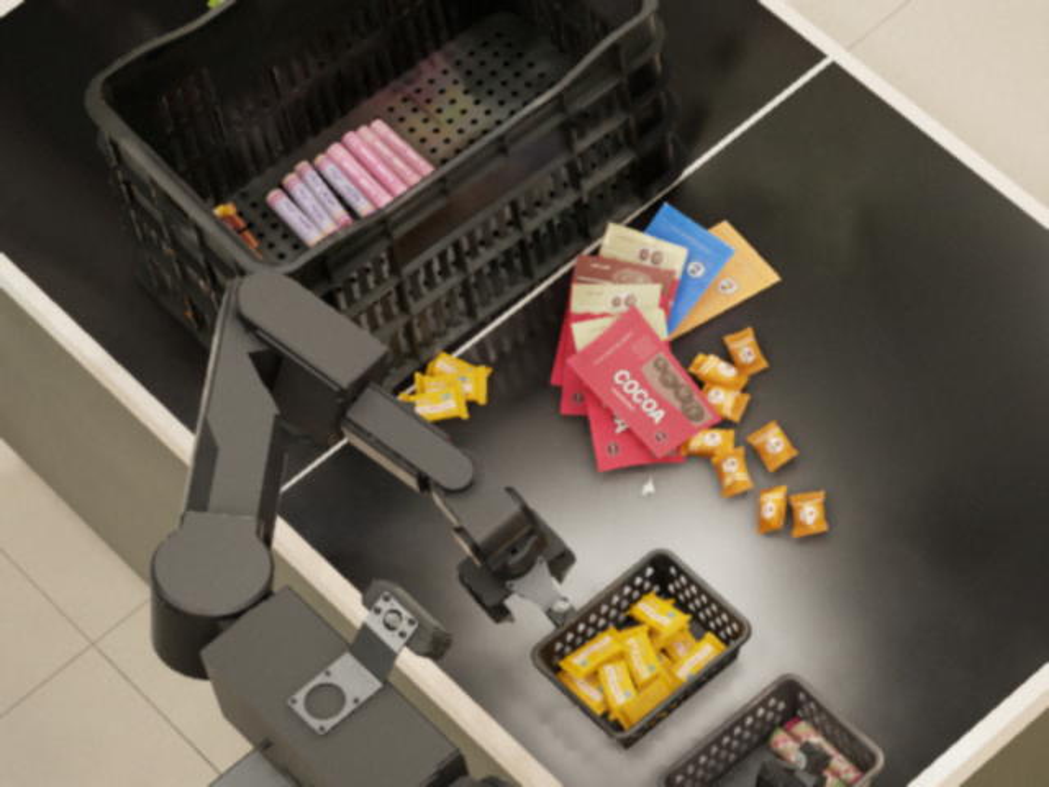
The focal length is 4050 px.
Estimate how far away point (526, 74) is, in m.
4.856
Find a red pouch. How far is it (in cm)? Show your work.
Position in the image: (640, 354)
Edge pixels: (601, 334), (687, 439)
Apparent span = √((687 − 601)² + (439 − 334)²) = 136 px
Real span ≈ 15.3 cm
Depth = focal length × real span / apparent span = 4050 × 15.3 / 136 = 455.6 cm
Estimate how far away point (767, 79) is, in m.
4.824
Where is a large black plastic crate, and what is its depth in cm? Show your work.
Position in the image: (641, 104)
Edge pixels: (118, 195), (657, 195)
Apparent span = 657 − 118 = 539 px
Real span ≈ 62.9 cm
Depth = focal length × real span / apparent span = 4050 × 62.9 / 539 = 472.6 cm
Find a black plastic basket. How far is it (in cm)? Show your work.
Position in the image: (546, 668)
Edge pixels: (574, 703), (712, 588)
Apparent span = √((712 − 574)² + (703 − 588)²) = 180 px
Real span ≈ 19.9 cm
Depth = focal length × real span / apparent span = 4050 × 19.9 / 180 = 447.8 cm
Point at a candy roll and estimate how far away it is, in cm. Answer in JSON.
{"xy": [354, 168], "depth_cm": 478.1}
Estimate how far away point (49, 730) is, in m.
5.381
